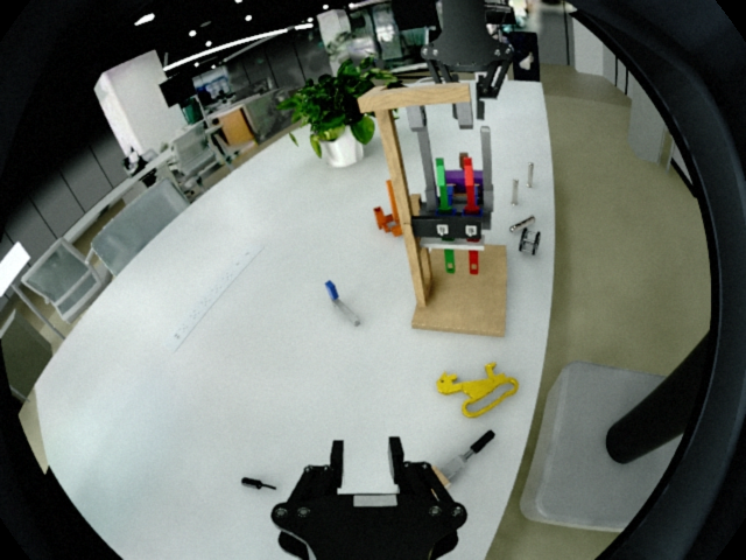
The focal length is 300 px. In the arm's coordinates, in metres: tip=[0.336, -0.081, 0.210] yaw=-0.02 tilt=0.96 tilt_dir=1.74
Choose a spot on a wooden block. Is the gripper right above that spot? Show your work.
Wooden block: at (441, 474)
Going straight down, the gripper lands at: (399, 476)
Offset right in the image: about 0.045 m
Offset up in the image: about -0.007 m
Image right, in the arm's axes = (cos(yaw), sin(yaw)) = (cos(-0.02), sin(-0.02)) = (1.000, -0.020)
Image up, in the arm's axes = (-sin(yaw), cos(yaw)) = (0.020, 1.000)
Move = offset right * image right + offset up * image up = 0.045 * (1.000, -0.020) + (-0.007) * (0.020, 1.000) = (0.045, -0.008) m
Target = tip + move = (0.336, -0.081) + (0.045, -0.008) = (0.381, -0.089) m
Length of the move = sqrt(0.045^2 + (-0.008)^2) = 0.046 m
Lined up (within 0.02 m)? 0.046 >= 0.02, so no
